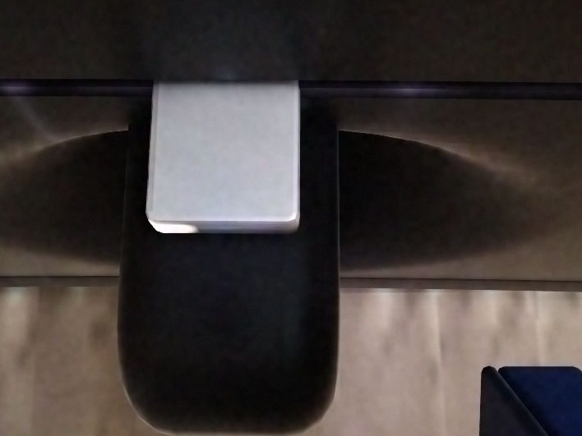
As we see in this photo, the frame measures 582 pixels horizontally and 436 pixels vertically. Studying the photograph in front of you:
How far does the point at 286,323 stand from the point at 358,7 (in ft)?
0.146

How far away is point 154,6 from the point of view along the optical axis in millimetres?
90

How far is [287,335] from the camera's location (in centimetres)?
11.1

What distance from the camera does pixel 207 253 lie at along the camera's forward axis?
113 millimetres

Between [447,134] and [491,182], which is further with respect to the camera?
[491,182]

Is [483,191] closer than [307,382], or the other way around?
[307,382]

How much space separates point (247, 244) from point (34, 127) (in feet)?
0.129

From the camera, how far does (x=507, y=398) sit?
8.9cm

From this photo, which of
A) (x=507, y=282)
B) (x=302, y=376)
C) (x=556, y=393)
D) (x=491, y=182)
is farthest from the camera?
(x=507, y=282)

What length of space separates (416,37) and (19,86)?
2.17 inches

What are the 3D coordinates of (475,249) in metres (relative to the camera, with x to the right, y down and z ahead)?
(0.046, 0.008, 0.202)

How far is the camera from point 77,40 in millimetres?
98

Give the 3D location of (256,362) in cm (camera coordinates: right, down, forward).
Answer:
(-0.5, 2.0, 11.2)

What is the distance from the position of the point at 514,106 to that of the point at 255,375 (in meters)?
0.053

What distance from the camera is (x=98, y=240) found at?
207 mm

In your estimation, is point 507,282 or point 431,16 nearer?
point 431,16

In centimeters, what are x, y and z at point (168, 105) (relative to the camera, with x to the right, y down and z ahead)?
(-1.7, -1.6, 11.0)

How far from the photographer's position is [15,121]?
0.397 feet

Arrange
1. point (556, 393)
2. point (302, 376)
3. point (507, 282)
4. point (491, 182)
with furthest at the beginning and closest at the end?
point (507, 282) > point (491, 182) > point (302, 376) > point (556, 393)

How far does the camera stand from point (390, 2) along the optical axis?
0.292 feet

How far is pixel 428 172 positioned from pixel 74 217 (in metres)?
0.086

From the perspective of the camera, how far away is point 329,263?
11.6cm

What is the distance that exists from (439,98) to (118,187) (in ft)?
0.345
